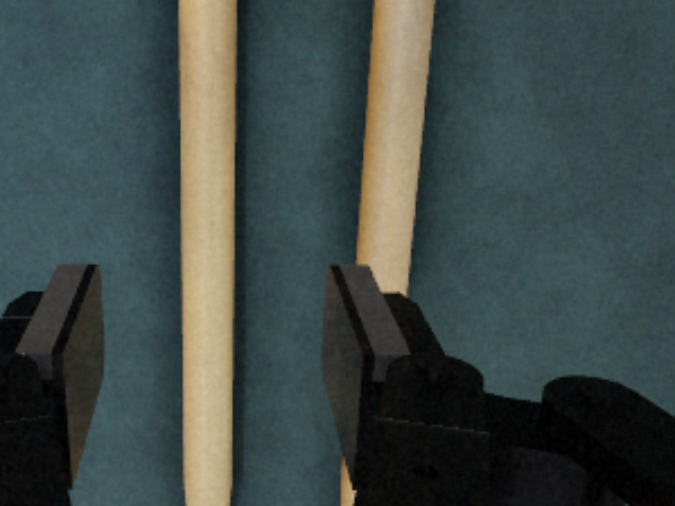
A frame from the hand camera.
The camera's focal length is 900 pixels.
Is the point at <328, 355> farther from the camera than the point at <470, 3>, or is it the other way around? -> the point at <470, 3>
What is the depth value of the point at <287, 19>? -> 248 mm
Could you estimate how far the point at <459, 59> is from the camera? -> 258 mm
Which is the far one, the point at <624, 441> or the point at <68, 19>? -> the point at <68, 19>
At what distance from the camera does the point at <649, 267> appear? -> 288 mm
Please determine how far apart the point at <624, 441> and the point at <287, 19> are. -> 173 mm
